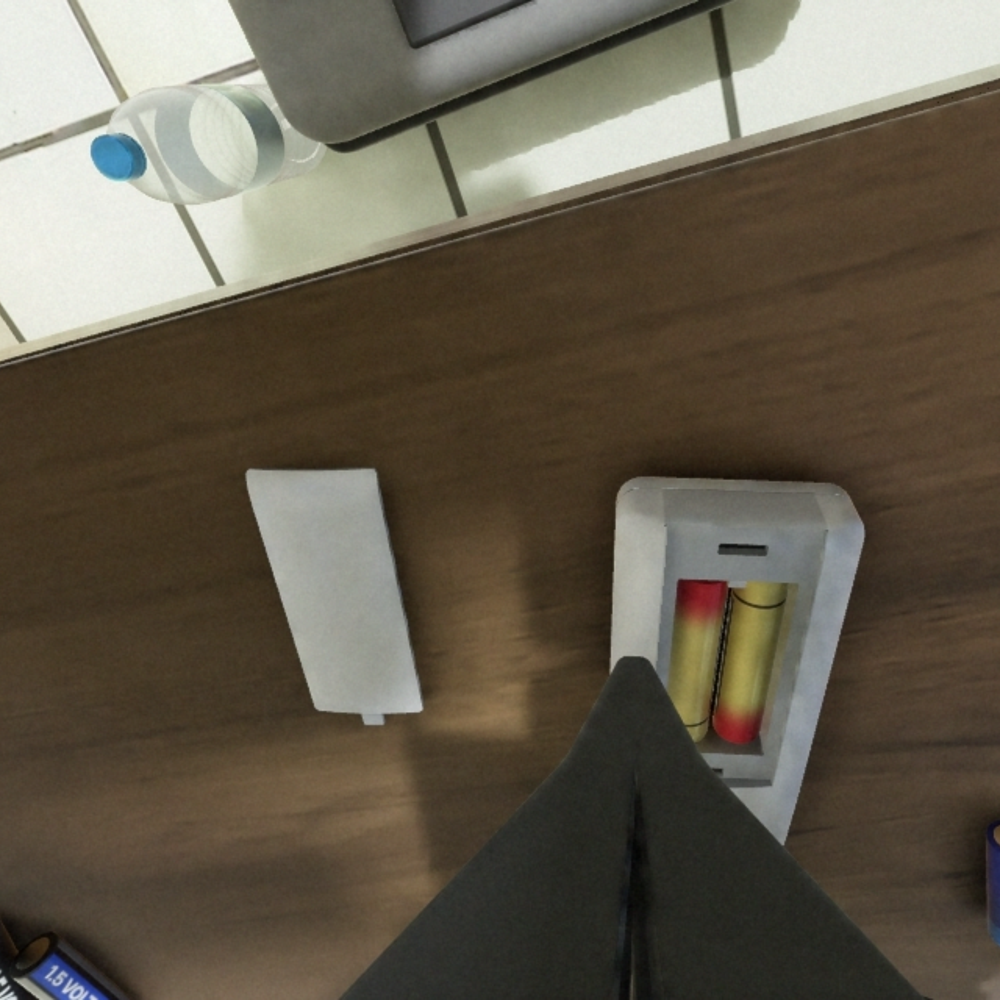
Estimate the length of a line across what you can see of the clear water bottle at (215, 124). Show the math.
True size ≈ 10.0 cm
Edges: (215, 84), (217, 199)
Size in pixels = √((217 - 215)² + (199 - 84)²) = 115 px
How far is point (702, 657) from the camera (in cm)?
13.9
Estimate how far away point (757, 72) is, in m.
0.73
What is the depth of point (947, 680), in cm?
16.2
